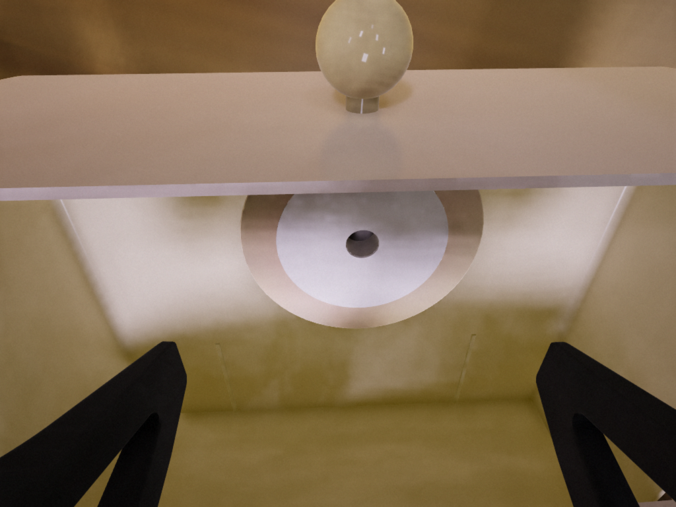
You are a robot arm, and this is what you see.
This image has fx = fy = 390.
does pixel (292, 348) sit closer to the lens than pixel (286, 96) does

No.

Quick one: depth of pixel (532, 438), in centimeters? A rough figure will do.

Maybe 20 centimetres.

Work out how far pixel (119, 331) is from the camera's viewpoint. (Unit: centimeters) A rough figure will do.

The camera is 18 centimetres from pixel (119, 331).

